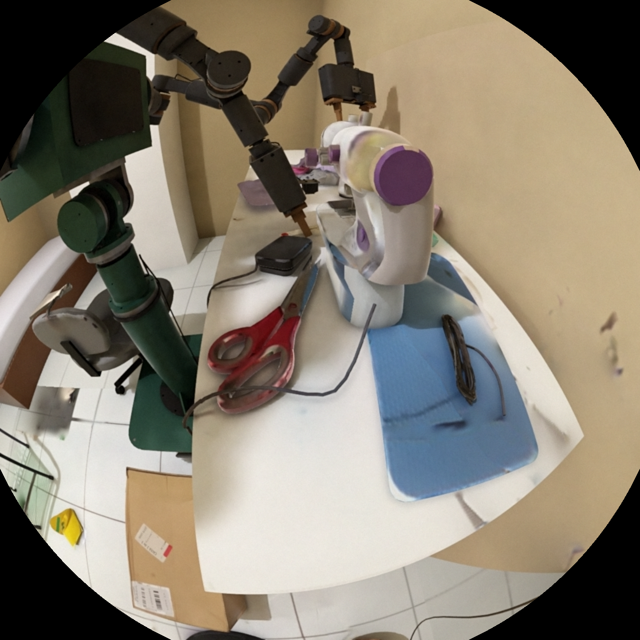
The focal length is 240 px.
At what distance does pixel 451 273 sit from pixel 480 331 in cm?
12.8

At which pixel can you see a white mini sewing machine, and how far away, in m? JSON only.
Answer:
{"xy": [368, 235], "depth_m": 0.205}

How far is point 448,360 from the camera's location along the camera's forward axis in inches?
9.40

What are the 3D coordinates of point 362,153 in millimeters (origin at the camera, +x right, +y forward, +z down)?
(30, 144, -118)

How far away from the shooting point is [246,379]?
0.21 metres

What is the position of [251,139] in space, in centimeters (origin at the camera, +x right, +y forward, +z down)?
(-9.8, 27.2, -25.9)

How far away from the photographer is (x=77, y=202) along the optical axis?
221 mm

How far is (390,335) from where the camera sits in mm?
260

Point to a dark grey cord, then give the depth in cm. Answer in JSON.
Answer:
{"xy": [332, 391], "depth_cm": 20.3}

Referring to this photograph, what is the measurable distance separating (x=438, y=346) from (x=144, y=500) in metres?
0.95

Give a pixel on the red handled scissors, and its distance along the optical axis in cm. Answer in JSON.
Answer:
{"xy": [274, 345], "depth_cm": 23.2}

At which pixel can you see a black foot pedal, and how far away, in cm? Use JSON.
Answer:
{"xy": [281, 255], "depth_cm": 31.9}

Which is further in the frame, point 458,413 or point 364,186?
point 458,413

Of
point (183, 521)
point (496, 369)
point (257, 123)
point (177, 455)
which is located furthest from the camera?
point (177, 455)

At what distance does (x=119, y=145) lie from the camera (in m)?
0.24

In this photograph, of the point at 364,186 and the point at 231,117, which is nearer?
the point at 364,186

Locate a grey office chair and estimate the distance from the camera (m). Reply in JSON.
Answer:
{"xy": [65, 336], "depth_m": 0.492}

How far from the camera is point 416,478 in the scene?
0.16 m

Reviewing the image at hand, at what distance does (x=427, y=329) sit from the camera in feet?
0.88

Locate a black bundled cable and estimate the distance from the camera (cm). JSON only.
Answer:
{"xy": [464, 389], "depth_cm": 19.9}

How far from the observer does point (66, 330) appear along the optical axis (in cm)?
47.5

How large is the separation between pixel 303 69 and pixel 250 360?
2.273ft

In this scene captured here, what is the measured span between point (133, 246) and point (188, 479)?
0.69 m
